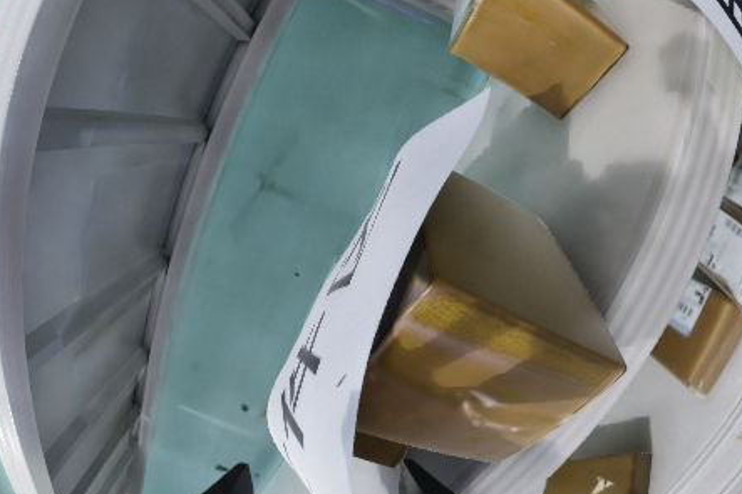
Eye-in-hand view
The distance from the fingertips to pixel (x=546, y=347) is 8.3 cm.
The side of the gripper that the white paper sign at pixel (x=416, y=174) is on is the right.
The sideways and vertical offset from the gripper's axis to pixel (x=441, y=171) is 4.5 cm right and 9.2 cm up.
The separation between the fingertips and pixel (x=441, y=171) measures 11.5 cm.
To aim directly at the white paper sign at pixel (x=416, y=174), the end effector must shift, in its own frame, up.
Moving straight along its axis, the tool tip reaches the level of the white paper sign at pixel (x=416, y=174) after 7.3 cm.
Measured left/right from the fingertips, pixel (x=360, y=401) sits 1.4 cm right.
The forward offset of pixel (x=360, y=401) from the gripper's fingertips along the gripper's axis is 3.6 cm.
